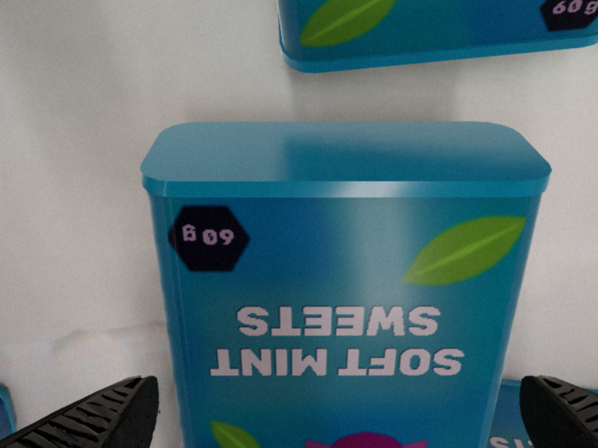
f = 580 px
Teleop check — nudging the hand 0.5 inches forward, would it still be short of pixel column 547, row 42? Answer yes or no.
Answer: yes
Moving forward 4 inches along where it's aimed, does the hand stay short of pixel column 0, row 428? Answer yes or no.
Answer: no
Sideways and up-down adjustment to point the claw at pixel column 0, row 428?
Answer: 5.2 inches left, 3.2 inches down
How far the fingers are from pixel column 304, row 43?
Answer: ~3.1 inches
Operator question: is pixel column 547, row 42 on the right of the gripper? Answer yes or no.
Answer: yes
How big a vertical shift, in the gripper's frame, aims the gripper at pixel column 547, row 42?
Answer: 3.0 inches up
